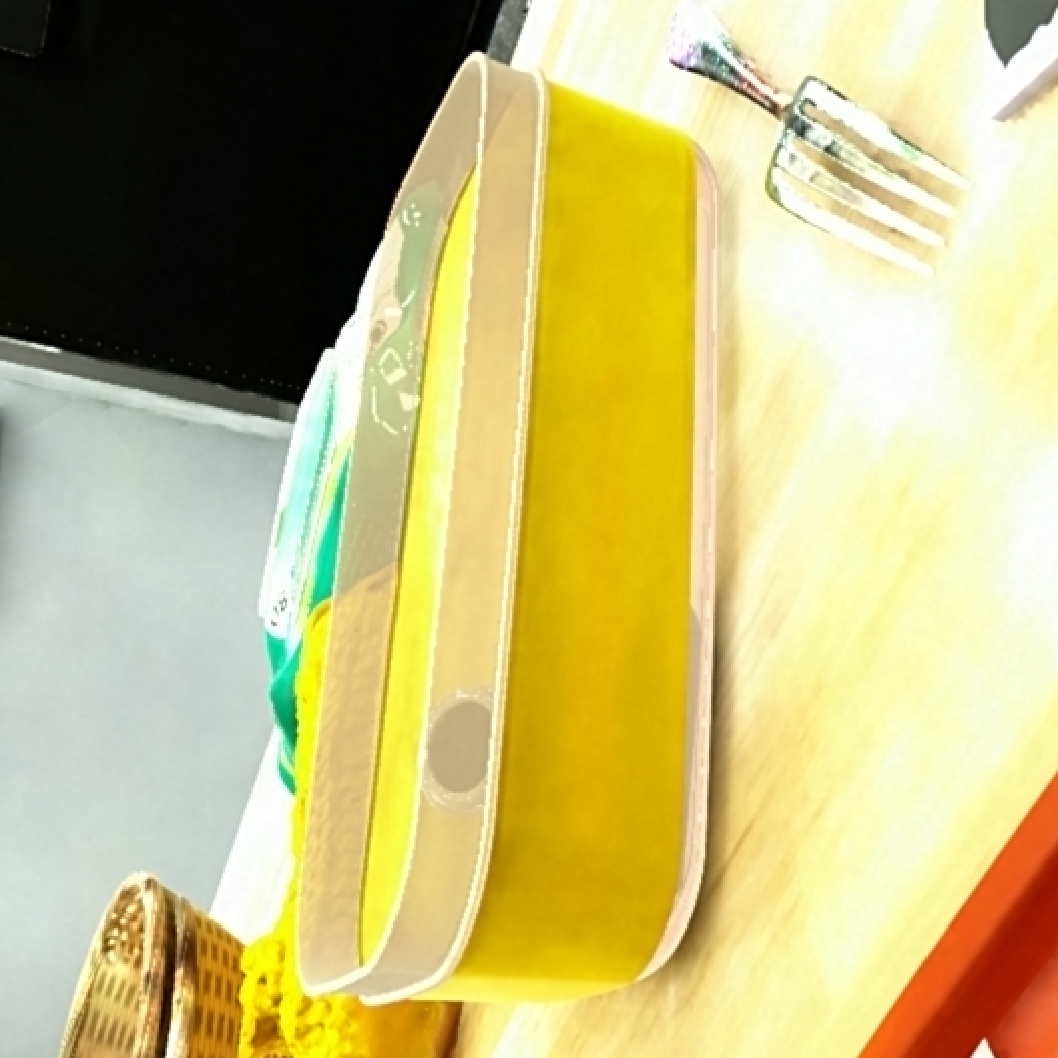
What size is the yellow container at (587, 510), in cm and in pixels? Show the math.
Physical span ≈ 21.8 cm
Opposite edges: (486, 1001), (590, 96)
Span in the image = √((590 − 486)² + (1001 − 96)²) = 911 px
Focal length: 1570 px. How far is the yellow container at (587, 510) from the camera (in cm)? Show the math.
Distance = focal length × physical span ÷ span in the image = 1570 × 21.8 ÷ 911 = 37.6 cm
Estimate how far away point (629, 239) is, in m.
0.383
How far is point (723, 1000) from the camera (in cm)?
32.8
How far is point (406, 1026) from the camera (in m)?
0.485
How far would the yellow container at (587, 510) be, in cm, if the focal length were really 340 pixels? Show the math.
Distance = focal length × physical span ÷ span in the image = 340 × 21.8 ÷ 911 = 8.1 cm
